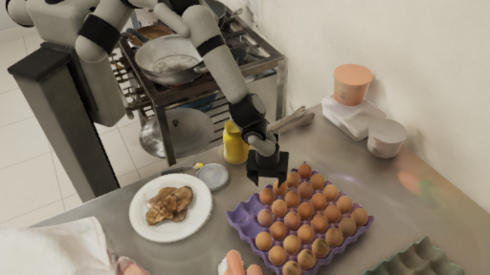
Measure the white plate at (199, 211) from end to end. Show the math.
True size ≈ 23.5 cm
Edges: (129, 208), (212, 208)
Size in pixels = 212 − 129 = 83 px
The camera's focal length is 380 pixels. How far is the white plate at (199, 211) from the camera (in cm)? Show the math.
Depth = focal length × true size ÷ size in pixels = 380 × 23.5 ÷ 83 = 107.6 cm
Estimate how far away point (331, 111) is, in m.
1.294
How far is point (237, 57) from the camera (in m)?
1.806
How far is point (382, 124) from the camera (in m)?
1.205
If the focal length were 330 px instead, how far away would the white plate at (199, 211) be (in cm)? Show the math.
Depth = focal length × true size ÷ size in pixels = 330 × 23.5 ÷ 83 = 93.4 cm
